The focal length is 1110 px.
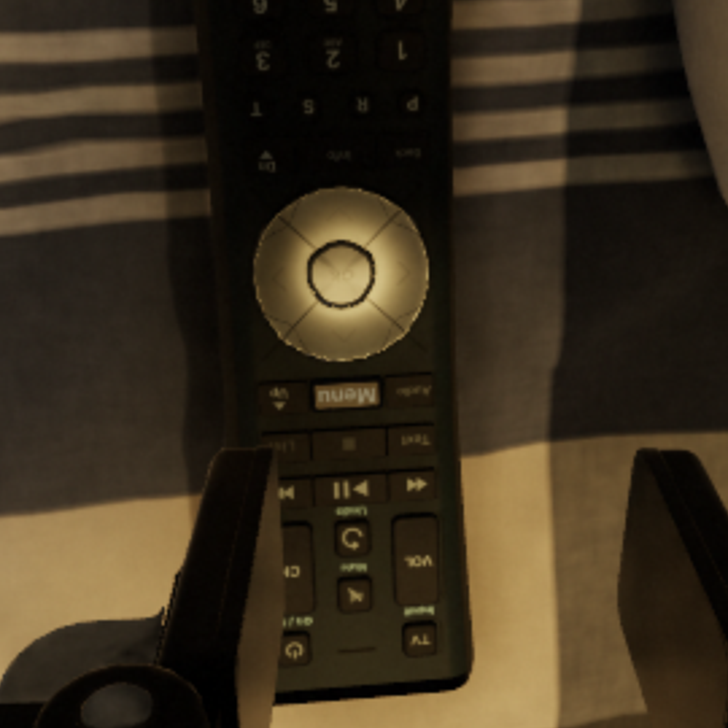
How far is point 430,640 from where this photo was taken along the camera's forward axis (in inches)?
9.12

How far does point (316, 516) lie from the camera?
0.736 ft

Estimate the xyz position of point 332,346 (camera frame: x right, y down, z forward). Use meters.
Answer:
(-0.006, -0.003, 0.215)

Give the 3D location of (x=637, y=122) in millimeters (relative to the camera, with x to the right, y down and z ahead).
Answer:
(56, -49, 228)

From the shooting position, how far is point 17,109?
0.721 ft

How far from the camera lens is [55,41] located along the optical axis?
0.218 meters

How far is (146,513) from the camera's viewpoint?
24.0 centimetres

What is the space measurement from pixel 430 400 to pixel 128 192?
74mm

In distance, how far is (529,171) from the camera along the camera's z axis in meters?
0.228

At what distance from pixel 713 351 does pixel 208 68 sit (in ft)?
0.405

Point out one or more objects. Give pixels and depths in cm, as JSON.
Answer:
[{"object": "remote", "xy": [297, 165], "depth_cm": 20.7}]

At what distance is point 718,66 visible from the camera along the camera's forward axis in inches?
7.50

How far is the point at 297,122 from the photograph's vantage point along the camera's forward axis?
0.206 metres
